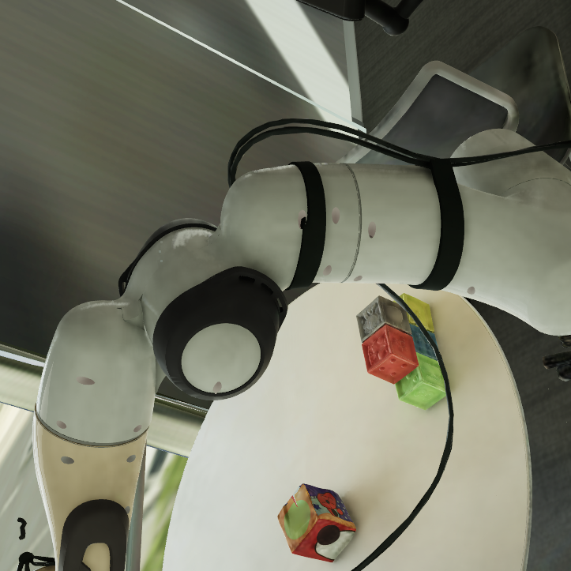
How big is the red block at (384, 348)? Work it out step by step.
Actual size ~ 7.6 cm
Opposite edges: (373, 334), (406, 375)
Size in pixels = sqrt((406 - 373)**2 + (375 - 334)**2) = 53 px
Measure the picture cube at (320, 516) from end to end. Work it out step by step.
Actual size ~ 12.1 cm
Opposite edges: (293, 554), (338, 494)
Size in pixels = sqrt((338 - 293)**2 + (554 - 494)**2) = 75 px
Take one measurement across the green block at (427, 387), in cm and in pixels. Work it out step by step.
Actual size ~ 6.1 cm
Opposite edges: (408, 374), (443, 397)
Size in pixels = sqrt((443 - 408)**2 + (397 - 374)**2) = 42 px
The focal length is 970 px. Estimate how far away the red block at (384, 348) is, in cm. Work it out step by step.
Distance from the camera = focal length * actual size / size in pixels = 970 * 7.6 / 53 = 139.1 cm
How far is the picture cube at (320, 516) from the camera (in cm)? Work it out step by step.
Distance from the camera = focal length * actual size / size in pixels = 970 * 12.1 / 75 = 156.5 cm
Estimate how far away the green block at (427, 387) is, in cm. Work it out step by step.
Distance from the camera = focal length * actual size / size in pixels = 970 * 6.1 / 42 = 140.9 cm
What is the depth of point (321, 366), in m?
1.703
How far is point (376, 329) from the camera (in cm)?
142.4
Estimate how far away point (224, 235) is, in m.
0.859
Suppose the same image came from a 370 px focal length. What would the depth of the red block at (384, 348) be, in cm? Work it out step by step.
Distance from the camera = focal length * actual size / size in pixels = 370 * 7.6 / 53 = 53.1 cm
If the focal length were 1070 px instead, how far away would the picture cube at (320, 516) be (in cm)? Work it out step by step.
Distance from the camera = focal length * actual size / size in pixels = 1070 * 12.1 / 75 = 172.6 cm
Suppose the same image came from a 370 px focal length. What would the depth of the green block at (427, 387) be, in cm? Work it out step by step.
Distance from the camera = focal length * actual size / size in pixels = 370 * 6.1 / 42 = 53.7 cm
